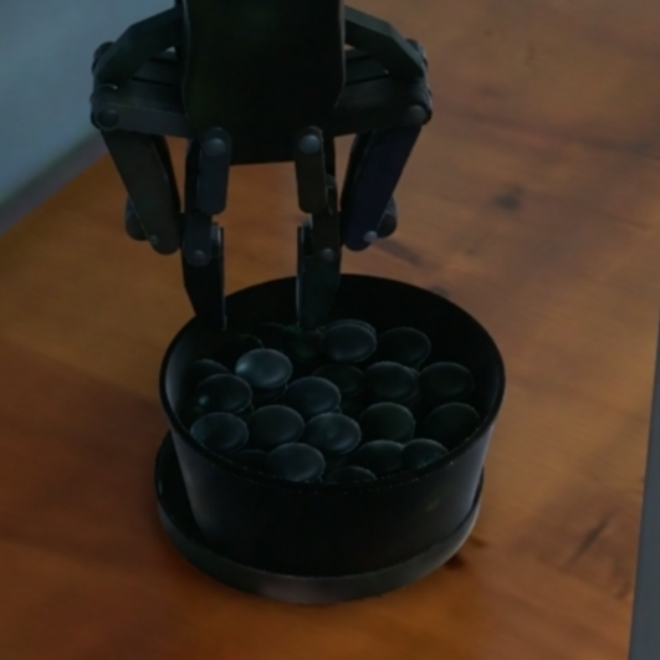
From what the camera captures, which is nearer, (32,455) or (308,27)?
(308,27)

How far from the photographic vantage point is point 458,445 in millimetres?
1063

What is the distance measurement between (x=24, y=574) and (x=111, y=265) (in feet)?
0.64

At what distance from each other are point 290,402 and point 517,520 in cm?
10.1

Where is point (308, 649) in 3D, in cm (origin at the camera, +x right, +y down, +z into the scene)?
(-0.8, 11.4, 103.3)

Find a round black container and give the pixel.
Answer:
[405,572]

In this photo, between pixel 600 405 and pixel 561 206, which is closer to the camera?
pixel 600 405

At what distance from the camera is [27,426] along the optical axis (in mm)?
1132

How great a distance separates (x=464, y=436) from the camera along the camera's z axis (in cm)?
105.9

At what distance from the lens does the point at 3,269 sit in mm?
1214

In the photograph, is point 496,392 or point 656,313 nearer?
point 496,392

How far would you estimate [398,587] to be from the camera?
1055mm

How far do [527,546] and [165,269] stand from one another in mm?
224

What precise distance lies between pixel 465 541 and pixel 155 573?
0.380 feet

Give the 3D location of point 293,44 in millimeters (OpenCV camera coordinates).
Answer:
(-12, -96, 971)

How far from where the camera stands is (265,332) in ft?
3.60

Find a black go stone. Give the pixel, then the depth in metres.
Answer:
(270, 375), 1.071 metres

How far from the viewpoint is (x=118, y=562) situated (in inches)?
42.09

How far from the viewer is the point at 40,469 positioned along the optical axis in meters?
1.11
